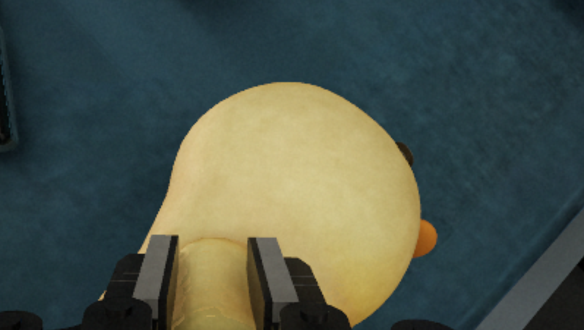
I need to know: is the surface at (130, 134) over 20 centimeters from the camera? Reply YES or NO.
YES
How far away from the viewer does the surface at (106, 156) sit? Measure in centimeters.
35.1 centimeters
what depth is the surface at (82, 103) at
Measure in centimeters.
34.9 centimeters
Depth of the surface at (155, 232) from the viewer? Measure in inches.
7.5 inches
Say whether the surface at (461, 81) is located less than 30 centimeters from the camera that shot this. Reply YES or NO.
NO
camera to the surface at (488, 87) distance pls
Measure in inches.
16.9 inches
